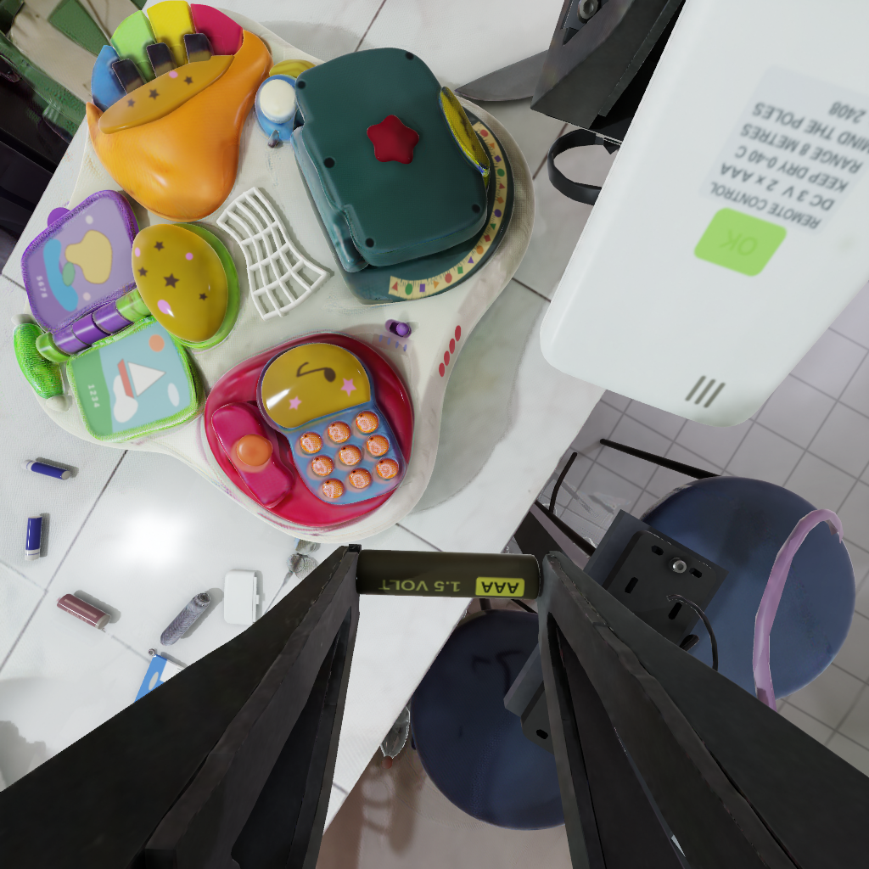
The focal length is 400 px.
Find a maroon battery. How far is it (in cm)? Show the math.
Location: (72, 604)
Edges: (60, 598), (106, 623)
Apparent span = √((106 − 60)² + (623 − 598)²) = 52 px
Physical span ≈ 5.0 cm
Distance = focal length × physical span / apparent span = 400 × 5.0 / 52 = 38.5 cm
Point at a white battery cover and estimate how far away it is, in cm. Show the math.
Location: (239, 613)
Edges: (241, 569), (241, 624)
Apparent span = 624 − 569 = 55 px
Physical span ≈ 5.3 cm
Distance = focal length × physical span / apparent span = 400 × 5.3 / 55 = 38.5 cm
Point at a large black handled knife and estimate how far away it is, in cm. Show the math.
Location: (490, 86)
Edges: (500, 68), (513, 99)
Apparent span = √((513 − 500)² + (99 − 68)²) = 34 px
Physical span ≈ 3.0 cm
Distance = focal length × physical span / apparent span = 400 × 3.0 / 34 = 35.3 cm
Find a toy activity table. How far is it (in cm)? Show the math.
Location: (306, 214)
Edges: (182, 461), (355, 51)
Apparent span = √((355 − 182)² + (461 − 51)²) = 445 px
Physical span ≈ 30.5 cm
Distance = focal length × physical span / apparent span = 400 × 30.5 / 445 = 27.4 cm
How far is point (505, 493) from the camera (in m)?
0.378
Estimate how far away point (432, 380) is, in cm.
30.6
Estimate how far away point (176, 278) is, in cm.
26.9
